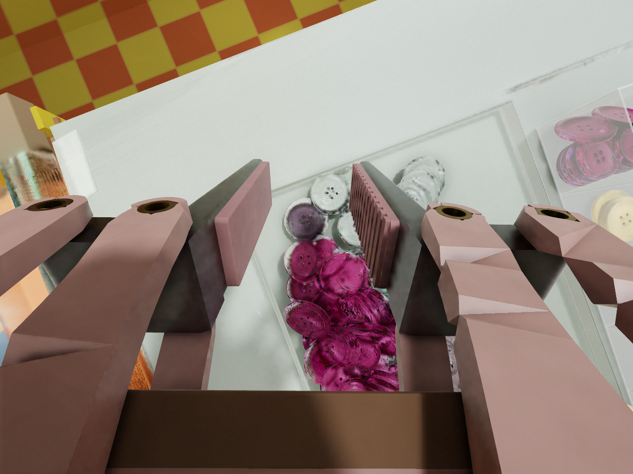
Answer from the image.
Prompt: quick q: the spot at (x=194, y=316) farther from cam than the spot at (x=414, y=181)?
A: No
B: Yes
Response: A

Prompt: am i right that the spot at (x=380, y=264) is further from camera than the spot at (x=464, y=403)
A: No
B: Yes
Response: B

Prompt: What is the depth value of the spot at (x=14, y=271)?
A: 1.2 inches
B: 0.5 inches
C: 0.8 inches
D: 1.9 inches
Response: A

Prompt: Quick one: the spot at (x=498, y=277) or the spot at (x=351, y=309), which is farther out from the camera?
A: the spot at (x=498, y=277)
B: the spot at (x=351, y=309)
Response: B

